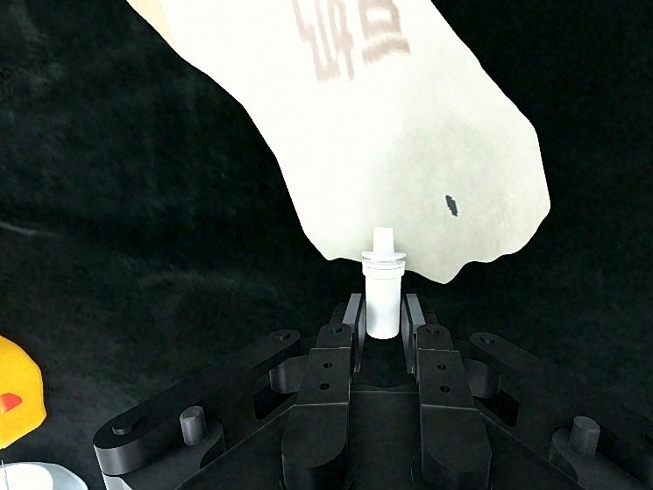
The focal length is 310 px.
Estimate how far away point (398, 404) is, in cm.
7.8
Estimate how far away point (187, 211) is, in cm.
19.1
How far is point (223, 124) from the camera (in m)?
0.18
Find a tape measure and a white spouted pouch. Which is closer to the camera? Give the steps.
Tape measure: pixel (3, 394), depth ≈ 20.5 cm
White spouted pouch: pixel (441, 154), depth ≈ 12.8 cm
Comparison: 12.8 < 20.5
Closer: white spouted pouch
